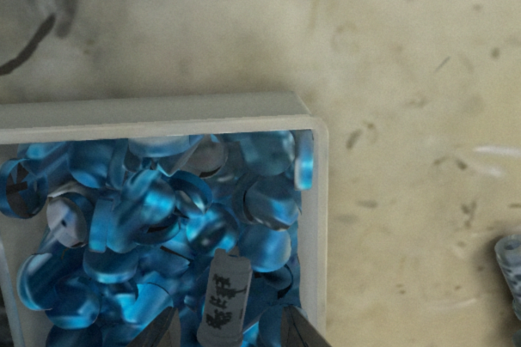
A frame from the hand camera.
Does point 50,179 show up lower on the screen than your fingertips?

No.

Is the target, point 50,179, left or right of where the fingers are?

Left, judging by the image.

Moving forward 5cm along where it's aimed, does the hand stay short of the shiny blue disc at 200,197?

No.

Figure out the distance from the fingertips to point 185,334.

I estimate 4.5cm.

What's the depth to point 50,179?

Point 50,179 sits about 15.5cm away.

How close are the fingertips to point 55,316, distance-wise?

5.4cm in a straight line.

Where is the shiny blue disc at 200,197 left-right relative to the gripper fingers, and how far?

Roughly 0.8cm to the left.

